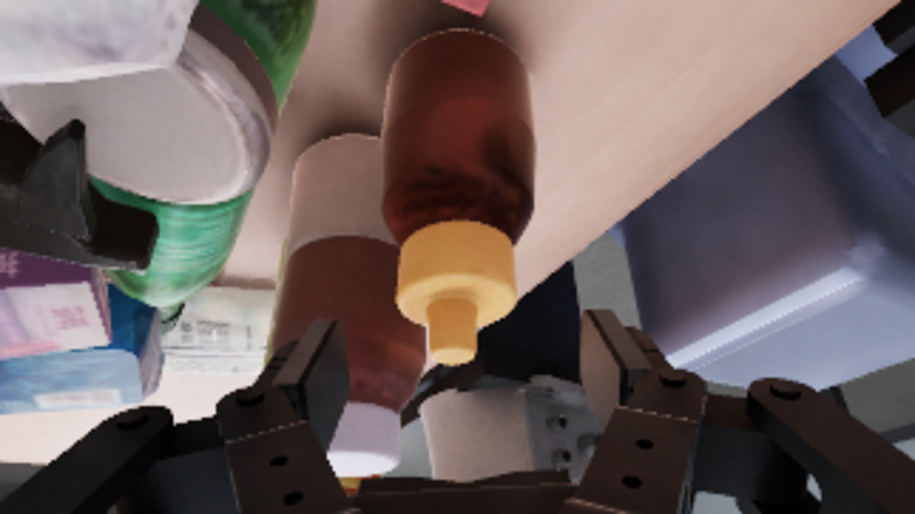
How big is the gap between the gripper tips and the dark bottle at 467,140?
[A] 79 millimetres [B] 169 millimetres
A
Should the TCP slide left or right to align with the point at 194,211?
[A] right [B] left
B
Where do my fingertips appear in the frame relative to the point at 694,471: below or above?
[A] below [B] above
B
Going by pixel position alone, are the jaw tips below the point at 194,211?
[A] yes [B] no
A
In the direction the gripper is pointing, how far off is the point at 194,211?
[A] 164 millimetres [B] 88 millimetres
B
